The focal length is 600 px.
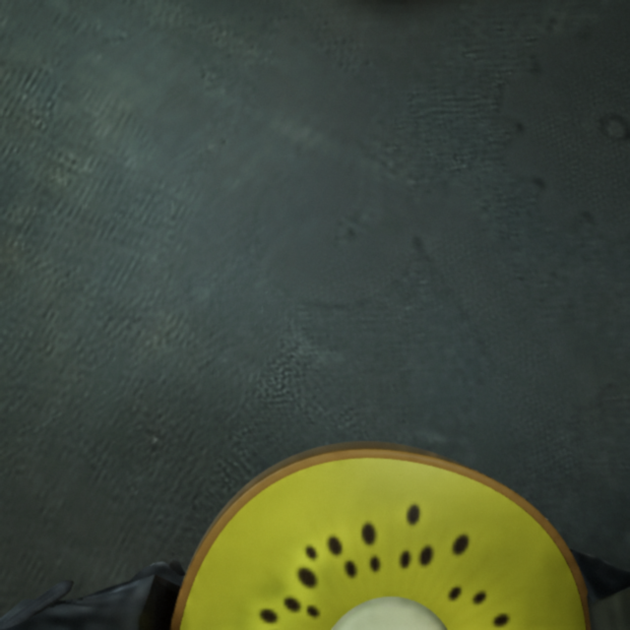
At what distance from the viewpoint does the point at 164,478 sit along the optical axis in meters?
0.146

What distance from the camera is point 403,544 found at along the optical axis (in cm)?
6.4

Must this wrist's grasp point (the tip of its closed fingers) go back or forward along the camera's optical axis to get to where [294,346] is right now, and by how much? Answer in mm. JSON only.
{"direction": "forward", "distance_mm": 74}

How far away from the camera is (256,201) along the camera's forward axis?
151 millimetres

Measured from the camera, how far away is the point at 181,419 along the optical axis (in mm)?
147

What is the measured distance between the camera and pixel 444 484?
65 mm

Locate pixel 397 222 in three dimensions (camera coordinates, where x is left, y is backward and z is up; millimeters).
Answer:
(-21, -151, 23)

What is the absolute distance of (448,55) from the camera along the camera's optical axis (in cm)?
15.5

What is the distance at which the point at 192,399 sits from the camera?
14.8 cm

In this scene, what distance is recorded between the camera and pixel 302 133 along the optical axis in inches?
6.00

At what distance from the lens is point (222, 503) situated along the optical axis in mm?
146

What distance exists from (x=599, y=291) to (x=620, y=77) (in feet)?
0.184

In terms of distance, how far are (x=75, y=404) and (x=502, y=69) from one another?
0.137 metres

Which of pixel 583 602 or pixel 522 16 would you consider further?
pixel 522 16

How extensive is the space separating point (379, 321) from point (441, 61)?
0.226 ft

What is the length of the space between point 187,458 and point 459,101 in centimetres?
11.3

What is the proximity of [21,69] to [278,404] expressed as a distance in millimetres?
107

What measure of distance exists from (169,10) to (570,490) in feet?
0.516

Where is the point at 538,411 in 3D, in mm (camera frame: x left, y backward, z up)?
(-56, -149, -24)

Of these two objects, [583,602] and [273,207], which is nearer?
[583,602]

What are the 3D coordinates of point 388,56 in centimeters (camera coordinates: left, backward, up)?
(-1.9, -15.4, 6.6)

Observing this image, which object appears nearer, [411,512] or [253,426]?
[411,512]

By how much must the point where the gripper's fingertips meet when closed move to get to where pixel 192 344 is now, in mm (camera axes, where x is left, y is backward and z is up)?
(38, -73, 26)

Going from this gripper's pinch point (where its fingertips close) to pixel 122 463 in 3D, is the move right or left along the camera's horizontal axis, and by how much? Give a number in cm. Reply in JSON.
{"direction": "left", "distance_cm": 5.4}

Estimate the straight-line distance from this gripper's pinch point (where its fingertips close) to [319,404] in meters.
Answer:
0.074
